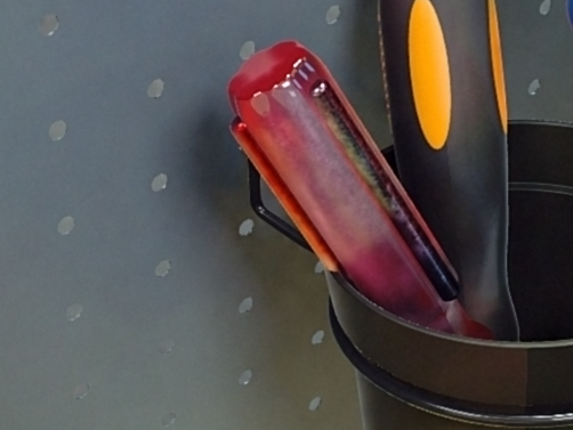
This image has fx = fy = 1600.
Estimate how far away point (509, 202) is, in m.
0.380
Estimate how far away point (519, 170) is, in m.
0.378
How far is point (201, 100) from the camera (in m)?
0.354
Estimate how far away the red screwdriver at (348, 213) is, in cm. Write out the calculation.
Real span ≈ 2.2 cm
Endpoints: (307, 240), (399, 181)
Span in pixels = sqrt((399 - 307)^2 + (240 - 181)^2) = 109 px
Distance from the camera = focal length * real span / span in pixels = 1600 * 2.2 / 109 = 32.3 cm
